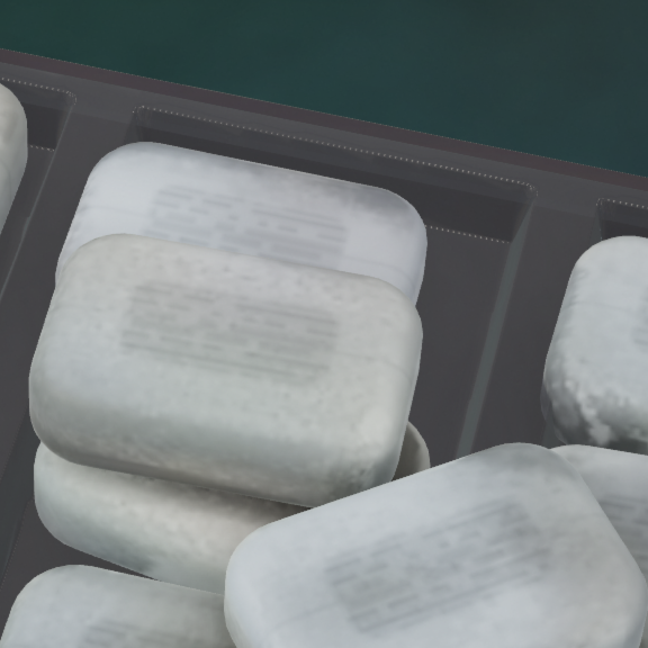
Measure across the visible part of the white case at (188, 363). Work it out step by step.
Real span ≈ 9.1 cm
Edge pixels: (39, 336), (411, 404)
Span in pixels = √((411 - 39)² + (404 - 336)²) = 378 px
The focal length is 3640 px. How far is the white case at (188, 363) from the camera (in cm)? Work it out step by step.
Distance from the camera = focal length × real span / span in pixels = 3640 × 9.1 / 378 = 87.6 cm
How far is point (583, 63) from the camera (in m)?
2.031
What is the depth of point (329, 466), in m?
0.855
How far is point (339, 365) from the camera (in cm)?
86.7
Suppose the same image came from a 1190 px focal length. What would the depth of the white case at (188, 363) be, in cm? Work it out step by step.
Distance from the camera = focal length × real span / span in pixels = 1190 × 9.1 / 378 = 28.6 cm
